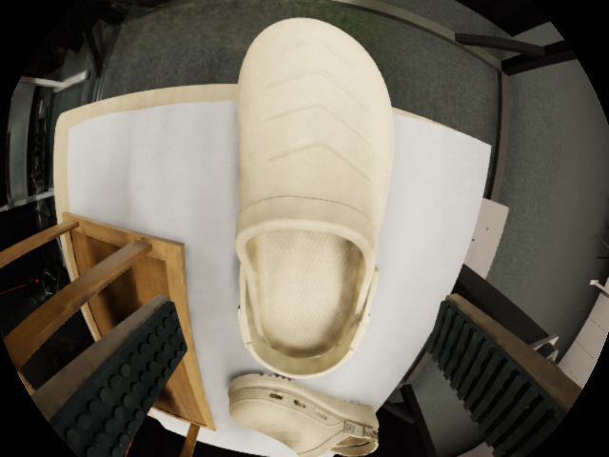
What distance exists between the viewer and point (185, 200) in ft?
0.592

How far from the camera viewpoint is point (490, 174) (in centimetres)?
76.5

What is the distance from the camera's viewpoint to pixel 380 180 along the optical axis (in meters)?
0.109

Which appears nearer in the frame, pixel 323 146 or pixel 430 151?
pixel 323 146

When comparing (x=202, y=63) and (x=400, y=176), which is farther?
(x=202, y=63)

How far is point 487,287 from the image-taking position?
36.2 cm

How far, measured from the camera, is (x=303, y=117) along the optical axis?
9.8 cm

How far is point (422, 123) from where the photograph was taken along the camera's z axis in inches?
6.26

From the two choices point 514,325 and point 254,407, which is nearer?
point 254,407

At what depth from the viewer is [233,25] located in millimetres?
599

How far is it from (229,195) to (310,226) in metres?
0.122

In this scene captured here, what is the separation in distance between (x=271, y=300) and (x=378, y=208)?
0.111 meters

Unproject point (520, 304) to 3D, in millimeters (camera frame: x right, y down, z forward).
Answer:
(1589, 558, 1010)

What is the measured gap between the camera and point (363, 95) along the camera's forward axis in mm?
102

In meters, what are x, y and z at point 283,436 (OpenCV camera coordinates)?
(-0.027, 0.266, 0.194)

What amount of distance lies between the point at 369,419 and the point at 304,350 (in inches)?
8.94

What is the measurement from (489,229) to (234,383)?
2.519 feet

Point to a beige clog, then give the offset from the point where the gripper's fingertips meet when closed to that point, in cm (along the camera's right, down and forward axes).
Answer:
[331, 156], offset (1.1, -6.0, 2.8)
